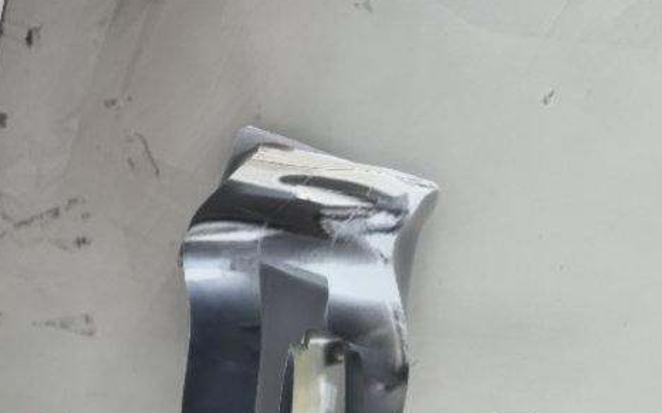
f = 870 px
Is the spot at 294,305 more remote from the camera than the spot at 230,402? Return a boolean. -> true
Camera-to-spot at 381,382 range? -> 33 cm
how far apart the spot at 294,305 and the spot at 230,402 -> 6 cm
Give me the range from the camera to the spot at 213,287. -> 33 cm
In this picture, how far from the camera is the spot at 370,171? -> 35 cm
